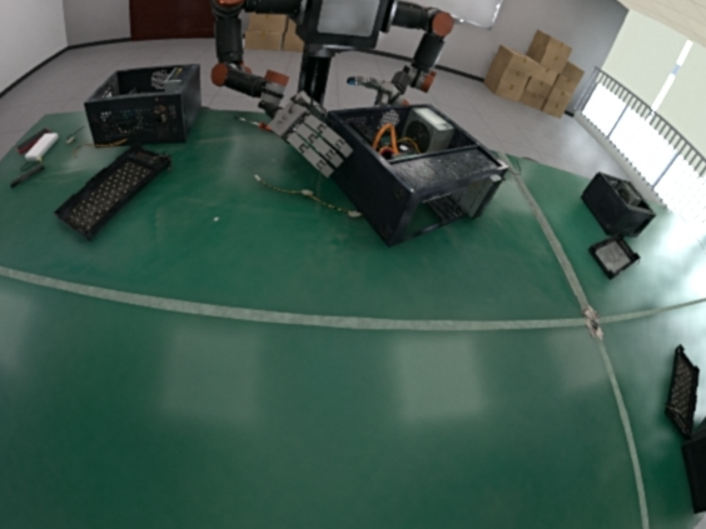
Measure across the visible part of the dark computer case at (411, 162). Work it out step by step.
Real size ≈ 43.7 cm
Edges: (367, 107), (458, 220)
Size in pixels = sqrt((458 - 367)^2 + (220 - 107)^2) = 145 px
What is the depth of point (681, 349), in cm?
75.3
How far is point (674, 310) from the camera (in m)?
0.928
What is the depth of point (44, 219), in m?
0.603
